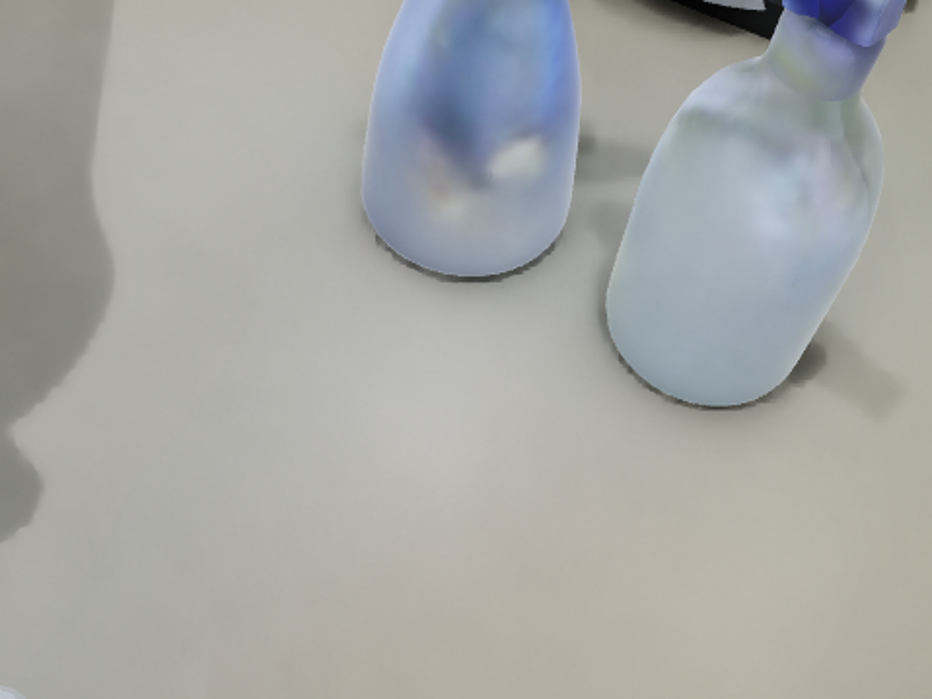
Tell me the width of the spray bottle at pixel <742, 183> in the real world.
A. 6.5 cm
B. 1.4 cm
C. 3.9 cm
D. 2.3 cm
A
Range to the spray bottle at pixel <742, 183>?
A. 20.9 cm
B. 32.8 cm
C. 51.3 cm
B
